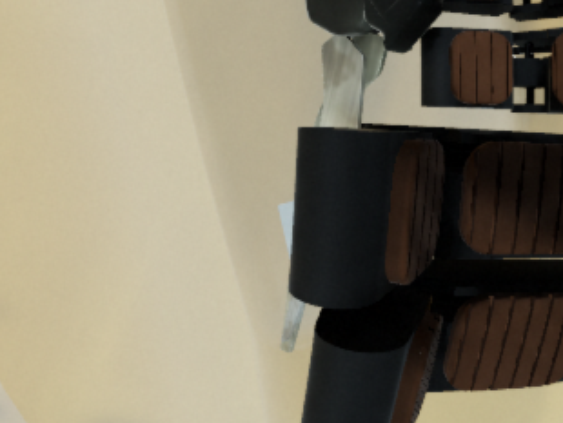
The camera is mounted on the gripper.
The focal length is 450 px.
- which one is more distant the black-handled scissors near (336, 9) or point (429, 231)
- I'd go with the black-handled scissors near (336, 9).
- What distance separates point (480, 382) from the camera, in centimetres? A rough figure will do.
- Somewhere near 7 cm.
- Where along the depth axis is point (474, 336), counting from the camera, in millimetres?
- That's 67 mm.
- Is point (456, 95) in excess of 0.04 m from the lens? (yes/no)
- Yes
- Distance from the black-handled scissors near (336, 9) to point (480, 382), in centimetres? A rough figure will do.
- About 9 cm apart.
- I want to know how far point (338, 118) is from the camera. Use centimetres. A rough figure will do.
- About 12 cm from the camera.
